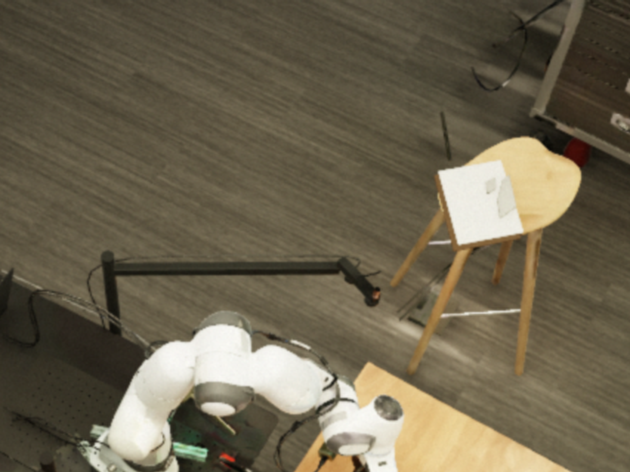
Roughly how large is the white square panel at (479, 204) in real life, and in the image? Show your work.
Actual size ≈ 21.3 cm
Opposite edges: (443, 214), (514, 196)
Size in pixels = √((514 - 443)² + (214 - 196)²) = 73 px
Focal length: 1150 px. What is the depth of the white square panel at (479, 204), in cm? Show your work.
Depth = focal length × actual size / size in pixels = 1150 × 21.3 / 73 = 335.5 cm
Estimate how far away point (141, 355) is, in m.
3.118
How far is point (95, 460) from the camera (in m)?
2.886
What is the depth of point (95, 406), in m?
3.025
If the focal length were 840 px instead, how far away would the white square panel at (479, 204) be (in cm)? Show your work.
Depth = focal length × actual size / size in pixels = 840 × 21.3 / 73 = 245.1 cm
